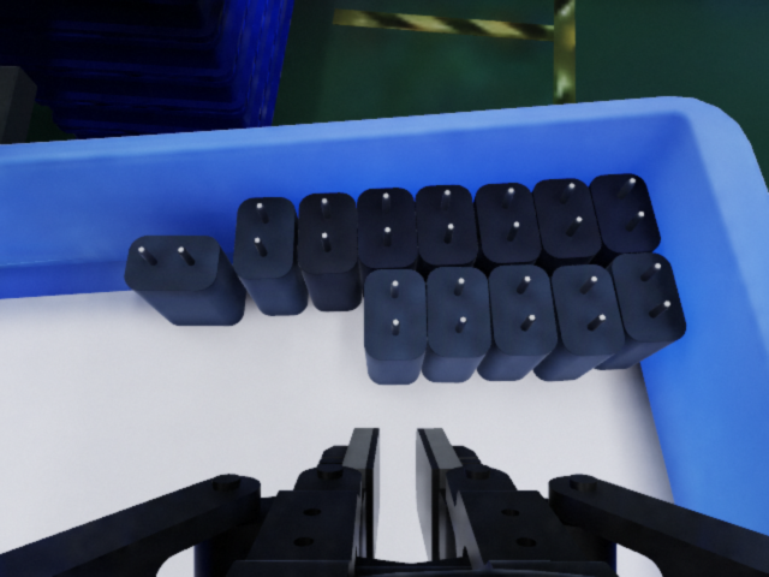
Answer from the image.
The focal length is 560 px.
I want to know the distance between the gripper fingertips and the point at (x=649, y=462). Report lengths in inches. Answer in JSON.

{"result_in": 5.8}

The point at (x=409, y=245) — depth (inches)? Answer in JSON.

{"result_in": 8.9}

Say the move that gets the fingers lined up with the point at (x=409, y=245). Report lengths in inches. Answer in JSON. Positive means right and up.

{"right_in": 0.2, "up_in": 2.5}

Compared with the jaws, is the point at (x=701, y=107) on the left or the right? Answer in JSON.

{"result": "right"}

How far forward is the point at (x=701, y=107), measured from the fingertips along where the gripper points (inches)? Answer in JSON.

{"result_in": 2.5}

